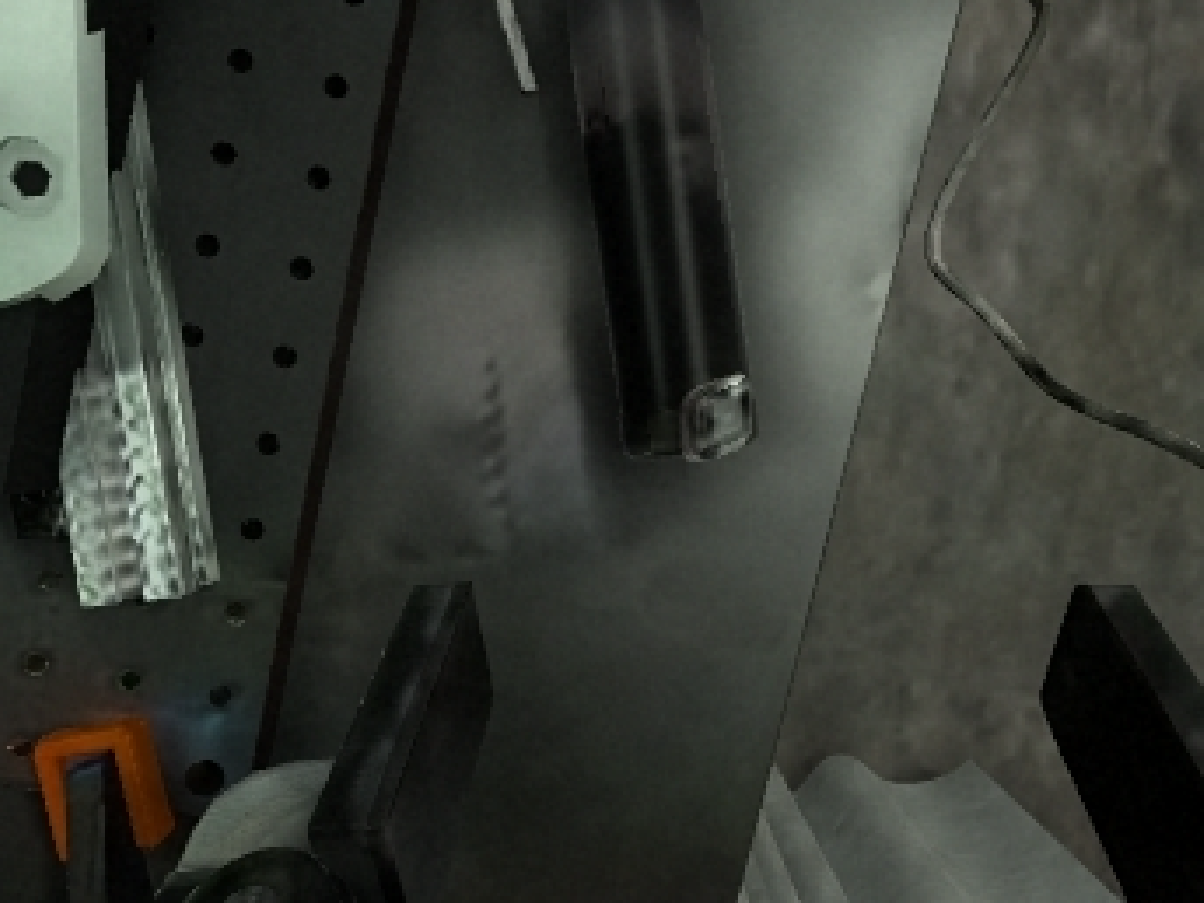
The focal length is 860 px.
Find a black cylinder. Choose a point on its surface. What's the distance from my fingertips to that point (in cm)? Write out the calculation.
Where the fingertips would meet: at (760, 598), depth ≈ 11.8 cm
Black cylinder: at (663, 351), depth ≈ 23.2 cm
Ahead = object depth - fingertip depth = 23.2 - 11.8 = 11.4 cm
Right of the fingertips ≈ -1.6 cm
Down from the fingertips ≈ -5.4 cm
Total distance = √(ahead² + right² + down²) = √(11.4² + (-1.6)² + (-5.4)²) = 12.7 cm
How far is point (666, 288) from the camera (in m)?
0.230
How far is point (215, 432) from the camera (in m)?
0.244
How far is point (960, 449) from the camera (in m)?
1.113
